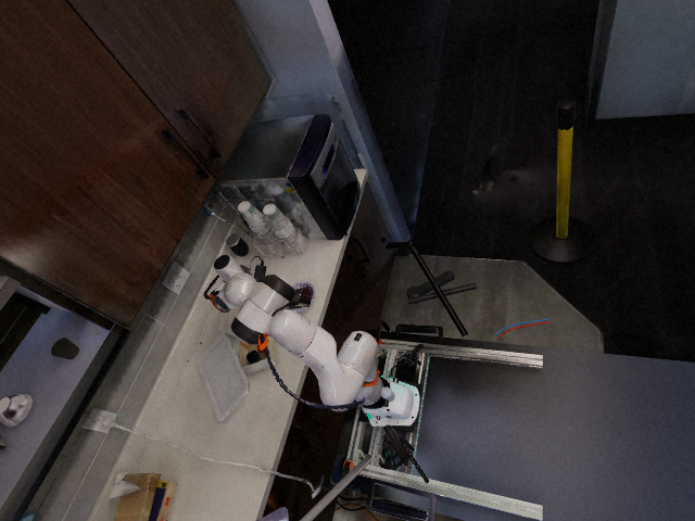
Of the wooden cabinet door located at (207, 87) and the stanchion located at (572, 239), the camera is farther from the stanchion.
The distance of the wooden cabinet door located at (207, 87) from the stanchion located at (572, 239) is about 2.1 metres.
The distance from the camera to the white power cable located at (111, 424) minus the distance to the spot at (74, 270) comes out to 0.4 metres.
Of the spot at (239, 366) and the spot at (533, 386), the shallower in depth is the spot at (533, 386).
In camera coordinates, the white tote lid located at (230, 392) has a depth of 1.6 metres.
